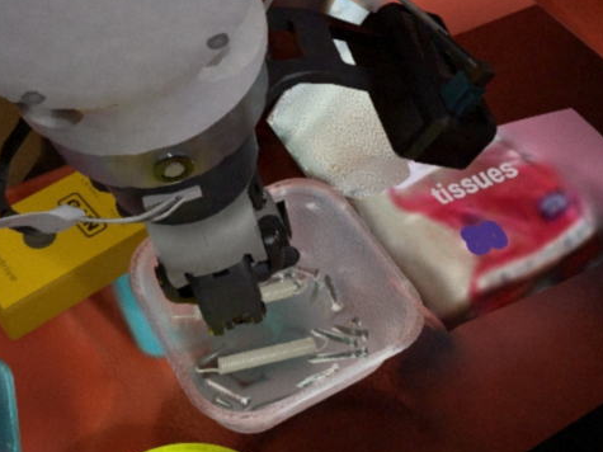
viewer distance to the spring at (283, 291): 45 cm
depth to pixel (131, 50): 22 cm
point-to-point distance the spring at (283, 291)–pixel (113, 127): 21 cm
